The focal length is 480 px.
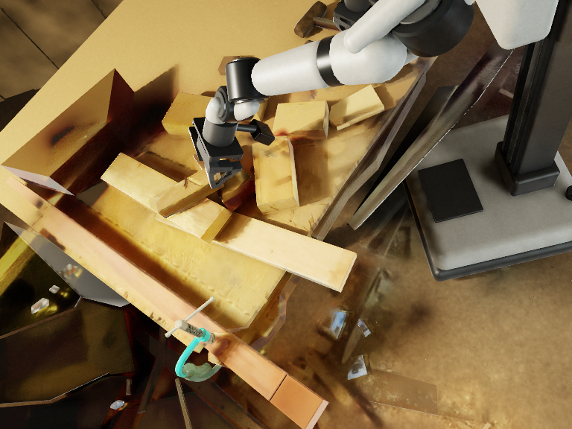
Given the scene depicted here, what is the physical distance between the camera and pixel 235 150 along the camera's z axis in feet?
2.787

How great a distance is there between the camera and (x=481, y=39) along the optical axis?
199.2 cm

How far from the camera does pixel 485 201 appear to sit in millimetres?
1479

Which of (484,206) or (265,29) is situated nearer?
(265,29)

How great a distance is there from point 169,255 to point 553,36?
89.4 centimetres

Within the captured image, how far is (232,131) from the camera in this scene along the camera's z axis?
0.829 metres

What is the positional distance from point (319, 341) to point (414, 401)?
0.352 meters

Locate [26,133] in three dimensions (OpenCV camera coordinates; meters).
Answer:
(-0.705, -0.220, 1.293)

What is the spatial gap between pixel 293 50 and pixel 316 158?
386mm

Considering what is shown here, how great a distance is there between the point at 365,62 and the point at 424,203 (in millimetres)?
1045

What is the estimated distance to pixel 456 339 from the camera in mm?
1506

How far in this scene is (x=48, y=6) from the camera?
2231mm

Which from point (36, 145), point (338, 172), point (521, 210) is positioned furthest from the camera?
point (521, 210)

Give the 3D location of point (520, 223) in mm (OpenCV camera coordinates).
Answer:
(702, 26, 1421)

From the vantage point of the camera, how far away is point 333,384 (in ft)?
5.064

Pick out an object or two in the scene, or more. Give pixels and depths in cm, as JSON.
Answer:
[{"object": "light wooden board", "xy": [258, 235], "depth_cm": 94.2}, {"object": "hammer", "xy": [317, 13], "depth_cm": 115.8}, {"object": "long wooden block", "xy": [133, 175], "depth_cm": 106.5}, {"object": "long reddish brown wooden plank", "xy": [300, 404], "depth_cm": 75.4}]

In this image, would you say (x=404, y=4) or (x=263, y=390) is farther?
(x=263, y=390)

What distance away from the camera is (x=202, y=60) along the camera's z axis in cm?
123.5
